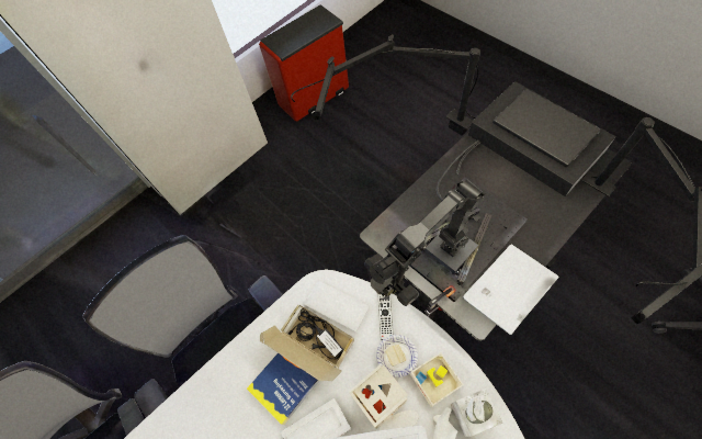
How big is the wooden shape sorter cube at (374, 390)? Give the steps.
True span ≈ 14.4 cm
Edges: (364, 378), (393, 413)
Span in the image = √((393 − 364)² + (413 − 378)²) = 45 px
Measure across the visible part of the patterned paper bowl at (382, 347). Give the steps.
True span ≈ 14.8 cm
Edges: (381, 342), (414, 368)
Span in the image = √((414 − 381)² + (368 − 342)²) = 42 px
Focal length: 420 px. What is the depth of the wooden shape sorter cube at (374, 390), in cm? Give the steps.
Distance = focal length × true span ÷ span in the image = 420 × 14.4 ÷ 45 = 134.4 cm
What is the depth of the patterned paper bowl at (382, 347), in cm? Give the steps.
Distance = focal length × true span ÷ span in the image = 420 × 14.8 ÷ 42 = 148.0 cm
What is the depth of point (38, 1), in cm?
158.7
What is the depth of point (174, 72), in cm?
218.7
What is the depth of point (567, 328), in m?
2.319
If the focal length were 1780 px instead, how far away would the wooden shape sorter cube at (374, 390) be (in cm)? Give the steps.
Distance = focal length × true span ÷ span in the image = 1780 × 14.4 ÷ 45 = 569.6 cm
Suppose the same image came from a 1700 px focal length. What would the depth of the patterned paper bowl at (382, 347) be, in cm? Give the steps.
Distance = focal length × true span ÷ span in the image = 1700 × 14.8 ÷ 42 = 599.0 cm
